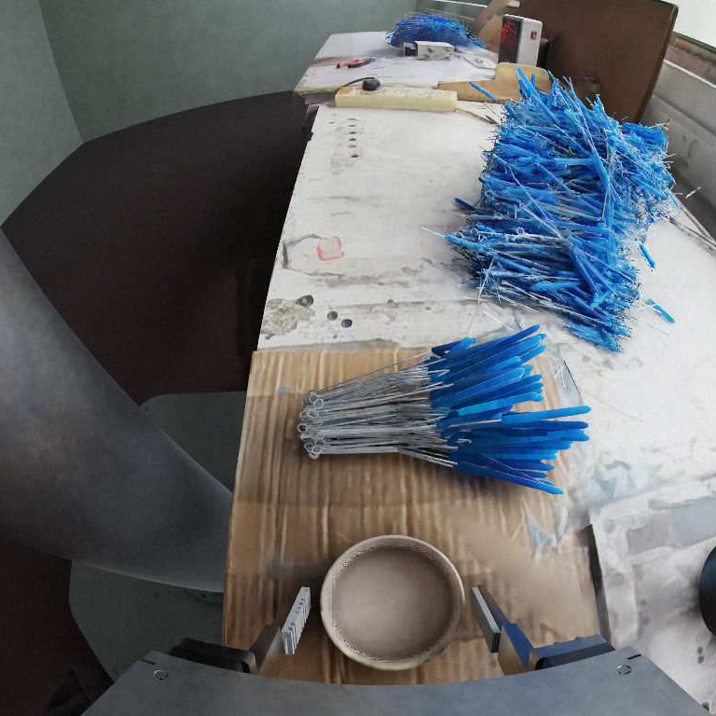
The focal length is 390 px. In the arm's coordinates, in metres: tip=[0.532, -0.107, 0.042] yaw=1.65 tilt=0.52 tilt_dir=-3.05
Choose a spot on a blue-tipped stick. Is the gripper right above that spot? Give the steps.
Blue-tipped stick: pixel (461, 383)
Going straight down, the gripper lands at: (389, 599)
Gap right in the picture ≈ 0.039 m
Gap up in the picture ≈ 0.107 m
Picture right, in the arm's axes = (cos(yaw), sin(yaw)) = (cos(1.65), sin(1.65)) = (-0.079, 0.997)
Picture up, in the arm's axes = (-sin(yaw), cos(yaw)) = (-0.997, -0.079)
Move = gap right × picture right + gap up × picture up = 0.039 × (-0.079, 0.997) + 0.107 × (-0.997, -0.079) = (-0.110, 0.030) m
New position = tip + move = (0.532, -0.107) + (-0.110, 0.030) = (0.422, -0.077) m
Distance to move = √((-0.110)² + 0.030²) = 0.114 m
Lined up (within 0.02 m)? 0.114 ≥ 0.02, so no
